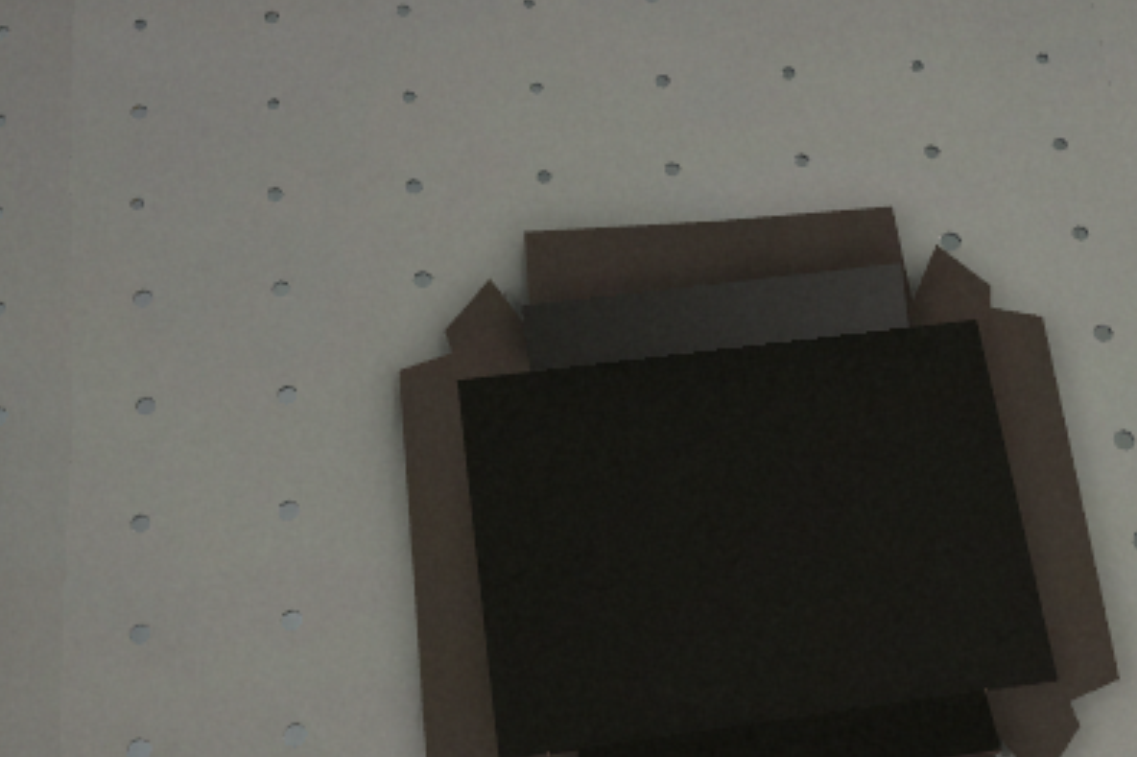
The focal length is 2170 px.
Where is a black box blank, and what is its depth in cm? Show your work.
Pixel: (706, 542)
Opposite edges: (414, 576), (1087, 527)
Span in pixels = sqrt((1087 - 414)^2 + (576 - 527)^2) = 675 px
Physical span: about 14.8 cm
Depth = focal length * physical span / span in pixels = 2170 * 14.8 / 675 = 47.6 cm
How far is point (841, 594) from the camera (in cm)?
46.9
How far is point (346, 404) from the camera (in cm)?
48.3
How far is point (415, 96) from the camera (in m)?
0.52
